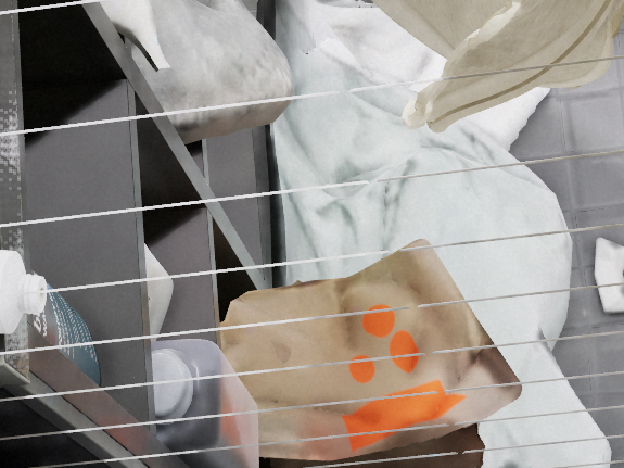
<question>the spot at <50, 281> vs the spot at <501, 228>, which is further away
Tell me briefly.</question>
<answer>The spot at <501, 228>.</answer>
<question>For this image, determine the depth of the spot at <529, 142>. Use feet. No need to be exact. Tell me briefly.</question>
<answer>Roughly 6 ft from the viewpoint.</answer>
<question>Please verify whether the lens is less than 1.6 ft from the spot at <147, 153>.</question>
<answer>no</answer>
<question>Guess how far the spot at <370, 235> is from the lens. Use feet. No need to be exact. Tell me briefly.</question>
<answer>Close to 5 ft.</answer>
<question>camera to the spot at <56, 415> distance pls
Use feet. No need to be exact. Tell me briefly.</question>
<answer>Roughly 3 ft from the viewpoint.</answer>
